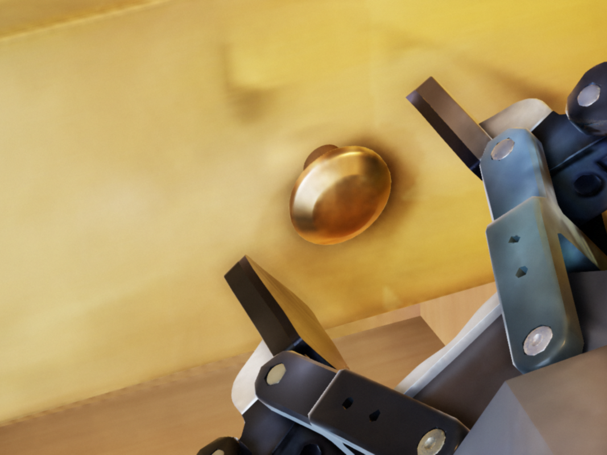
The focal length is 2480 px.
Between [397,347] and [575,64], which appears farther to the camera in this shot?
[397,347]

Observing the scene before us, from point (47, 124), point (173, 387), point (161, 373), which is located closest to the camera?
point (47, 124)

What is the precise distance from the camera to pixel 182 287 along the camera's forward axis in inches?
20.38

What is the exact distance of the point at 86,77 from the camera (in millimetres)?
490

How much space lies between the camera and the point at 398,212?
0.530 m

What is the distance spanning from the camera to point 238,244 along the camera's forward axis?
1.701 ft

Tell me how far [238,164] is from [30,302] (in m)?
0.051

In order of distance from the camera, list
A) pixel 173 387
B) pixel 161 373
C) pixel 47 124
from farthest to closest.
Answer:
pixel 173 387, pixel 161 373, pixel 47 124

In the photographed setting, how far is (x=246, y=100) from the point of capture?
50.5 centimetres

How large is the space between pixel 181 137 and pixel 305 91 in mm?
28

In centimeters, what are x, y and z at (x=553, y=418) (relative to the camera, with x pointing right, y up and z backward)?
(3.8, -2.9, -37.3)

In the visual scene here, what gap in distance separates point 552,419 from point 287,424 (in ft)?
0.331

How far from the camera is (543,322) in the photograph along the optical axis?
417mm

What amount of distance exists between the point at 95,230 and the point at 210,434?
0.811ft

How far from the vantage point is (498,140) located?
46.4cm

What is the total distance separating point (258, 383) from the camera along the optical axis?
1.538ft

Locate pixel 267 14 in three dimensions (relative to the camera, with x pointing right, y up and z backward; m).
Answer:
(-0.007, 0.043, -0.499)

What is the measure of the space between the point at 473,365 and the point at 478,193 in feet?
0.345

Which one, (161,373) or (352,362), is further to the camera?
(352,362)

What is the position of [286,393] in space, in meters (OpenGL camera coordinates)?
(-0.003, -0.031, -0.461)

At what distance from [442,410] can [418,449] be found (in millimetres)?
16

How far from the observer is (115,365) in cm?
51.9
